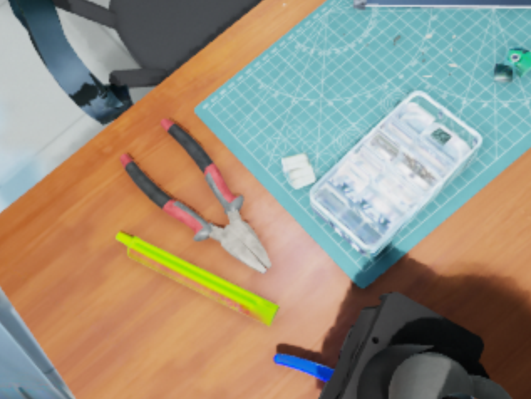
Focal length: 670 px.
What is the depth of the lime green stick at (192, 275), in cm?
58.0
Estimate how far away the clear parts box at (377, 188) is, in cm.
54.4
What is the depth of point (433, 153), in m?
0.534
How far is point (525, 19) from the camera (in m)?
0.570
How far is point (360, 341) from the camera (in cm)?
38.5
